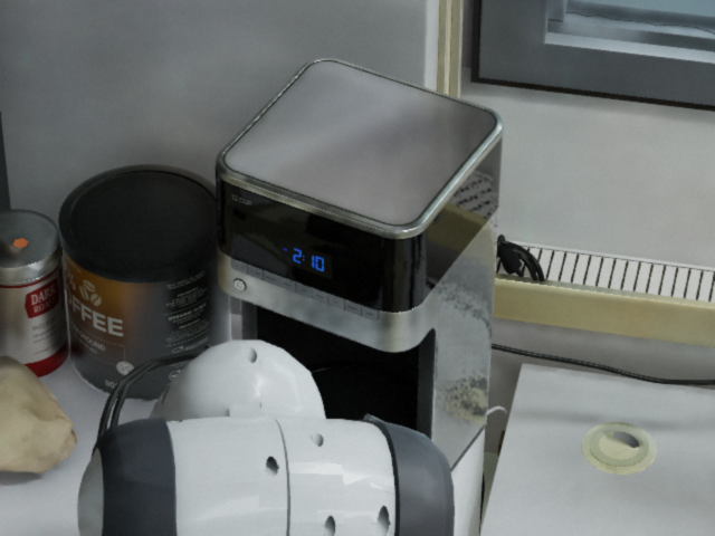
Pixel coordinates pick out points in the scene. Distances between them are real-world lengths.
The distance from point (x=48, y=3) to point (x=91, y=55) is 0.07 m.
The camera is separated from point (x=197, y=180) by 2.58 m.
From the lens, point (x=447, y=401) is about 2.43 m away.
A straight line from point (x=248, y=209) to point (x=9, y=109) would be 0.45 m long.
From the viewpoint of this photo, point (x=9, y=109) is 2.64 m away.
The distance between the lens and point (x=91, y=55) is 2.58 m.
